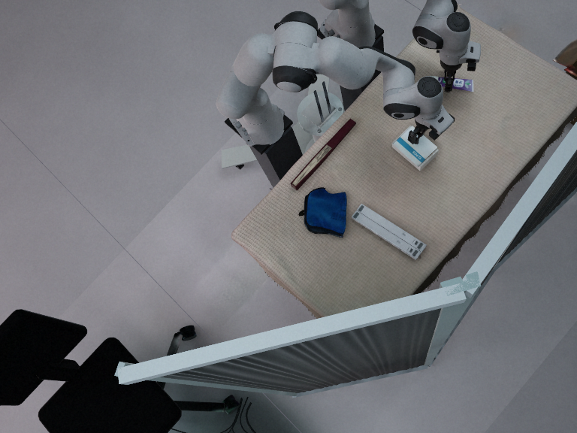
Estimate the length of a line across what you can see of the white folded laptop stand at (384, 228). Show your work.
True size ≈ 26.1 cm
Opposite edges: (356, 210), (421, 252)
Size in pixels = √((421 − 356)² + (252 − 210)²) = 77 px
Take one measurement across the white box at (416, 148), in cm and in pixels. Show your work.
True size ≈ 14.0 cm
Opposite edges: (400, 134), (430, 160)
Size in pixels = √((430 − 400)² + (160 − 134)²) = 40 px
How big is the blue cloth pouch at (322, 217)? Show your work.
True size ≈ 15.5 cm
Opposite edges: (320, 233), (326, 190)
Size in pixels = √((326 − 320)² + (233 − 190)²) = 43 px
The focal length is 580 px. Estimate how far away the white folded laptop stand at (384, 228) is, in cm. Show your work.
Depth = focal length × true size ÷ size in pixels = 580 × 26.1 ÷ 77 = 196.6 cm
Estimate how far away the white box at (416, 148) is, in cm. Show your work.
Depth = focal length × true size ÷ size in pixels = 580 × 14.0 ÷ 40 = 203.0 cm
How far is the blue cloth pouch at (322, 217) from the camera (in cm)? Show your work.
Depth = focal length × true size ÷ size in pixels = 580 × 15.5 ÷ 43 = 209.1 cm
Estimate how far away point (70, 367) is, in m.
2.238
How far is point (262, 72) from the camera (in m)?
1.638
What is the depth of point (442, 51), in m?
1.889
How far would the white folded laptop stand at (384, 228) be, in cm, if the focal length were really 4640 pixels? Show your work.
Depth = focal length × true size ÷ size in pixels = 4640 × 26.1 ÷ 77 = 1572.8 cm
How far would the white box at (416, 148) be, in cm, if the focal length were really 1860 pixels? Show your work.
Depth = focal length × true size ÷ size in pixels = 1860 × 14.0 ÷ 40 = 651.0 cm
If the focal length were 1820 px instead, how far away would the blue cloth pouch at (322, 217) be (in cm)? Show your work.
Depth = focal length × true size ÷ size in pixels = 1820 × 15.5 ÷ 43 = 656.0 cm
